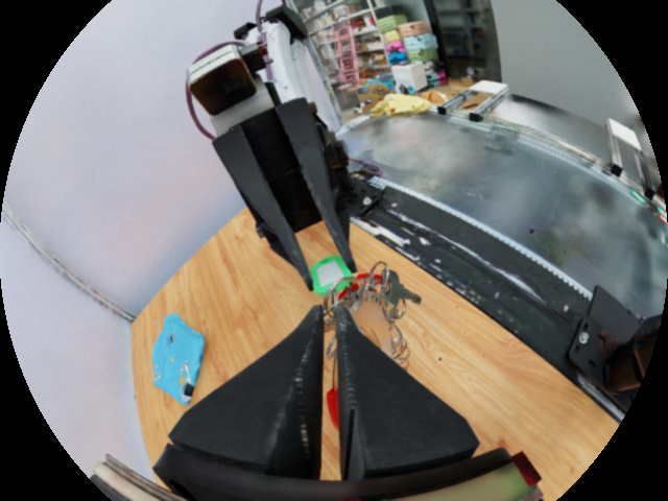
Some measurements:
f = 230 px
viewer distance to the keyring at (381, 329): 16 centimeters
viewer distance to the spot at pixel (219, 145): 13 centimeters
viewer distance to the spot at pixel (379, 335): 15 centimeters
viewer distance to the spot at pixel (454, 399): 21 centimeters
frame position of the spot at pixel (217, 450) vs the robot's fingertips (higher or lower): lower
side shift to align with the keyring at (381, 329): 4 centimeters right
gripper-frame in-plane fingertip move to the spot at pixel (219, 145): 7 centimeters left / 11 centimeters up
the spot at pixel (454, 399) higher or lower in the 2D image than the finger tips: lower
